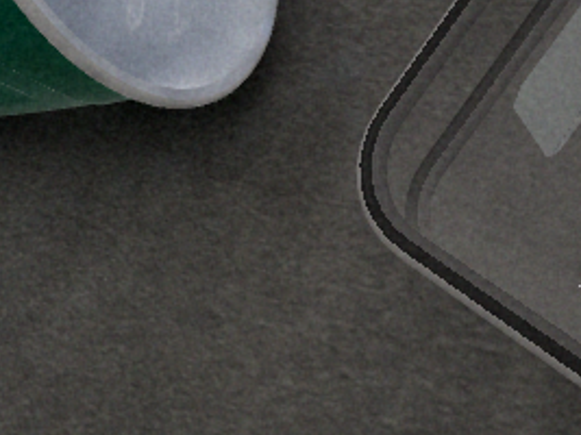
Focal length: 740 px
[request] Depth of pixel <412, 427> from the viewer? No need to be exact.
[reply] That's 16 centimetres.
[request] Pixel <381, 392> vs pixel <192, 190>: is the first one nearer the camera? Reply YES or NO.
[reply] YES
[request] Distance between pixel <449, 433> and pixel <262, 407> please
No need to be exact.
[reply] About 4 centimetres apart.
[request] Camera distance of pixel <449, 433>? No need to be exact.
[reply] Approximately 15 centimetres.
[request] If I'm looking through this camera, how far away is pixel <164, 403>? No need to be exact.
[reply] Somewhere near 18 centimetres.
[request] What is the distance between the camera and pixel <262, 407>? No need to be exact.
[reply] About 17 centimetres from the camera.
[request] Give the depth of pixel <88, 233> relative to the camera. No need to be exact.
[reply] About 21 centimetres.
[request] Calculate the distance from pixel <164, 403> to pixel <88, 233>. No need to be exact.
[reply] They're about 5 centimetres apart.
